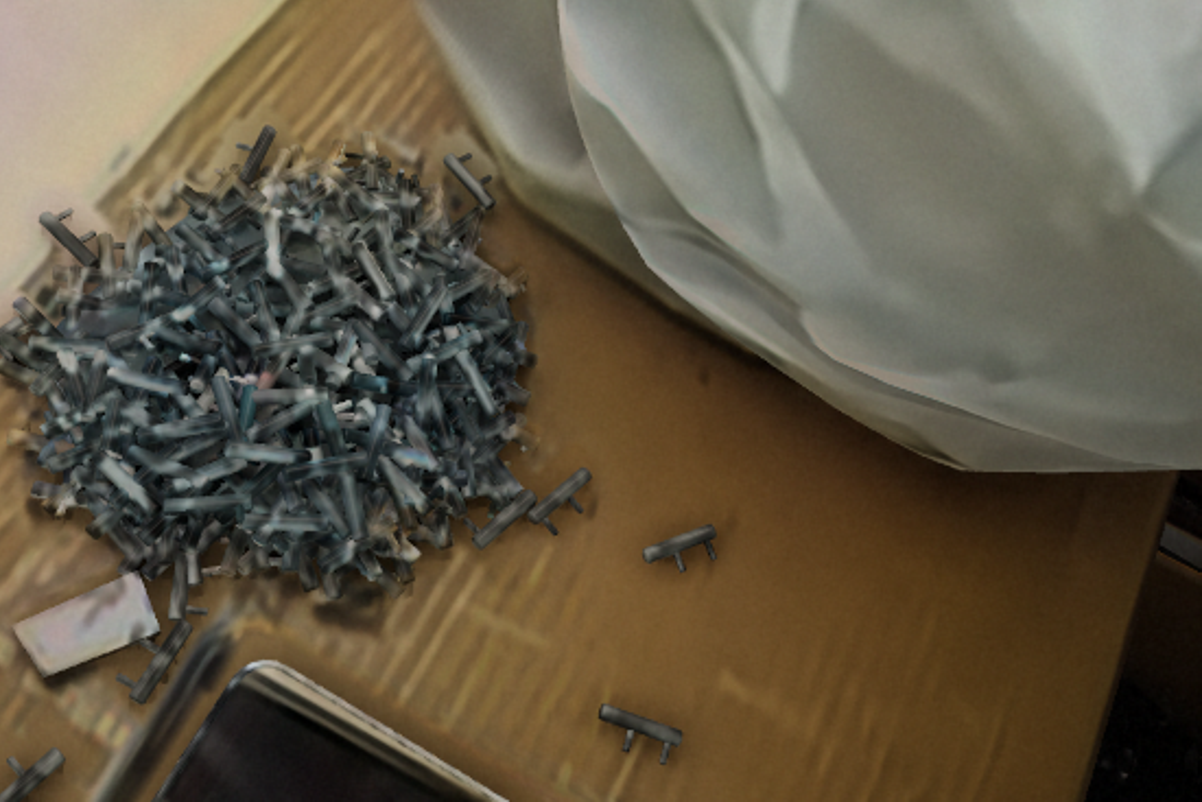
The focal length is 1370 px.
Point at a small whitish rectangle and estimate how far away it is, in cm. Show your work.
Position in the image: (105, 628)
Opposite edges: (74, 598), (100, 658)
Size in pixels = sqrt((100 - 74)**2 + (658 - 598)**2) = 65 px
True size ~ 1.6 cm
Distance = focal length * true size / size in pixels = 1370 * 1.6 / 65 = 33.7 cm
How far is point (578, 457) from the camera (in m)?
0.388
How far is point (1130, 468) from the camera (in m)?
0.358
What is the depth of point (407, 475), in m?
0.360
